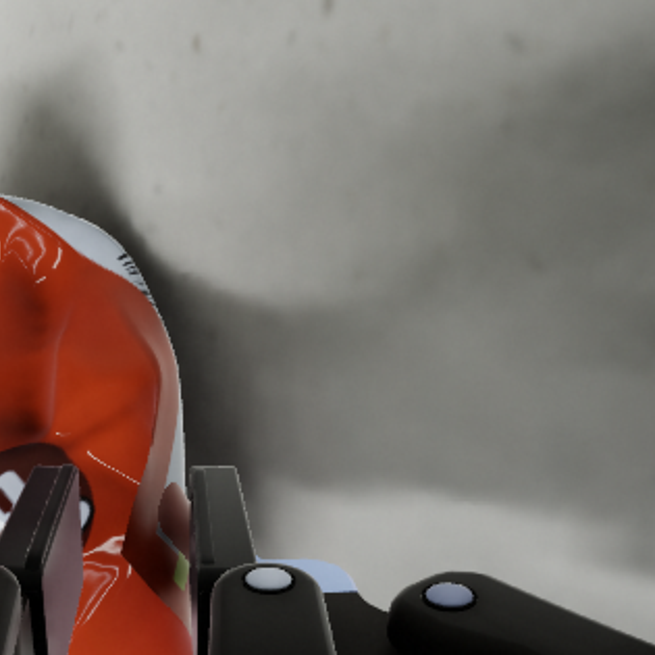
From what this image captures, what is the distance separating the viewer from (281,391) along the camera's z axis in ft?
0.49

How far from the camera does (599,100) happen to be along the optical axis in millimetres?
106

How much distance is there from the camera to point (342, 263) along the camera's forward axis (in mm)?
137

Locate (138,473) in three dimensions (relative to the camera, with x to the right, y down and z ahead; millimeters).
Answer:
(-35, 28, 149)

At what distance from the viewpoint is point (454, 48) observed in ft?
0.39

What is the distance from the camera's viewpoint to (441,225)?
0.12 m

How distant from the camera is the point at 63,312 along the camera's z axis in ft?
0.53

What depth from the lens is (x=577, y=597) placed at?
116mm

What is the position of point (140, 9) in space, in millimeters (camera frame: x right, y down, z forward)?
(-39, -68, 162)

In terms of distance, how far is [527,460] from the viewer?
0.12 m

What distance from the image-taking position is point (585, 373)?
0.369 ft

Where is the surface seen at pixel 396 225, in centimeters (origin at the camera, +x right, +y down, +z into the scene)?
(1.1, -1.6, 13.0)
